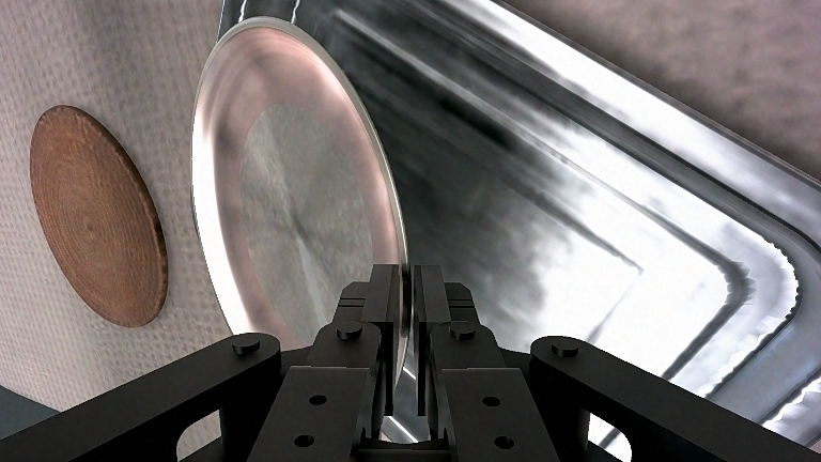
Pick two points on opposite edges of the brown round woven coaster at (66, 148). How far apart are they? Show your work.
True span ≈ 15.4 cm
Edges: (54, 107), (141, 326)
Span in pixels = √((141 − 54)² + (326 − 107)²) = 236 px
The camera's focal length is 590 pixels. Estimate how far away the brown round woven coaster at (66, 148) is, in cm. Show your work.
Distance = focal length × true span / span in pixels = 590 × 15.4 / 236 = 38.5 cm
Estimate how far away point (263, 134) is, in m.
0.22
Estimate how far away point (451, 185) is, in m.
0.23
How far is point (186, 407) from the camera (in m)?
0.09
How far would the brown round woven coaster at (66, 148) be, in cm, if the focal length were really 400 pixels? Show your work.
Distance = focal length × true span / span in pixels = 400 × 15.4 / 236 = 26.1 cm
